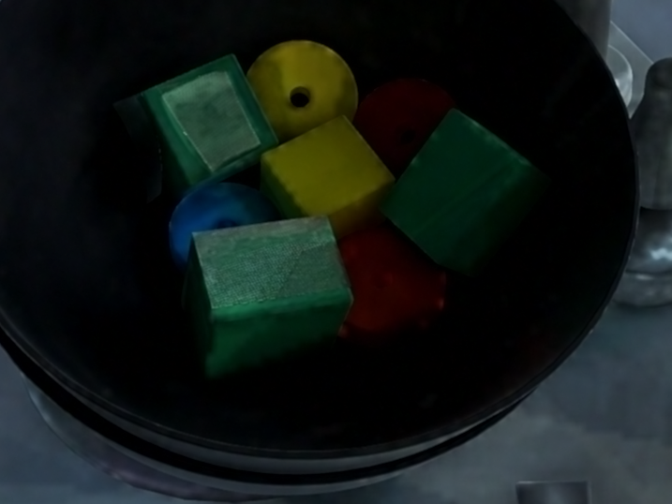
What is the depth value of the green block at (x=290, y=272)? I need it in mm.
272
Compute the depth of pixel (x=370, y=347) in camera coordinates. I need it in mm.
298
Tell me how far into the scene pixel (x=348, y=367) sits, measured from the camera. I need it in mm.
300
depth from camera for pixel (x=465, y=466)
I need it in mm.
302
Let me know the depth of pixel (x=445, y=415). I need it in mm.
273
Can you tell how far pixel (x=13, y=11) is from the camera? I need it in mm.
279
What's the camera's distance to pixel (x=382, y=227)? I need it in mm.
326
